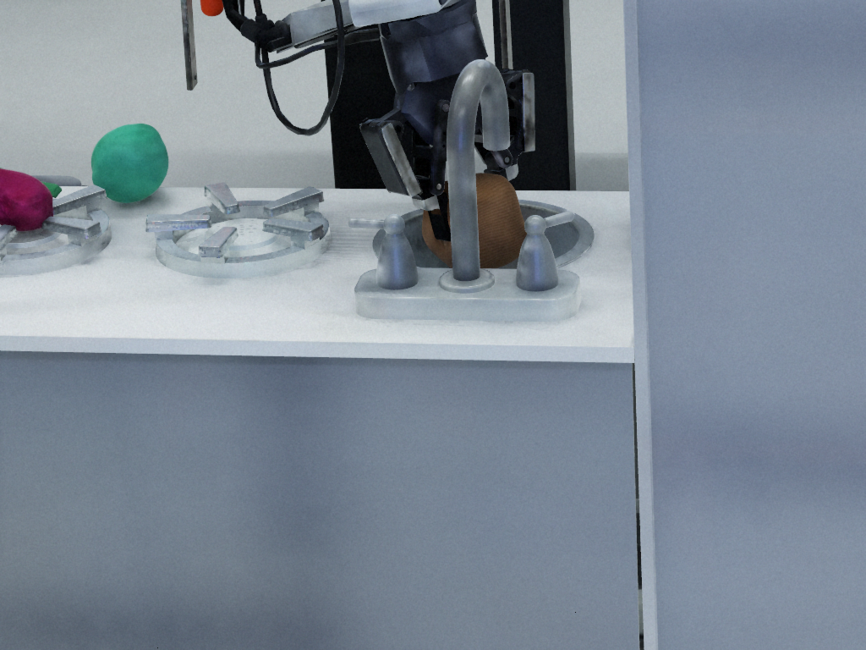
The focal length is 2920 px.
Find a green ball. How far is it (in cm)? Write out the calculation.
Location: (122, 171)
Endpoints: (127, 123), (132, 203)
Size in the image = sqrt((132 - 127)^2 + (203 - 123)^2) = 80 px
Actual size: about 6.2 cm
Depth = focal length * actual size / size in the image = 2920 * 6.2 / 80 = 226.3 cm
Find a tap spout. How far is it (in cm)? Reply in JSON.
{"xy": [489, 90], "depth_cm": 206.6}
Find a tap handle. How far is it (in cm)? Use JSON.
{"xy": [540, 266], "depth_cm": 203.2}
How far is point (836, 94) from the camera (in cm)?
190.1
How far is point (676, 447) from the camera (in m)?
2.019
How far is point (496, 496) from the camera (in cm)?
205.1
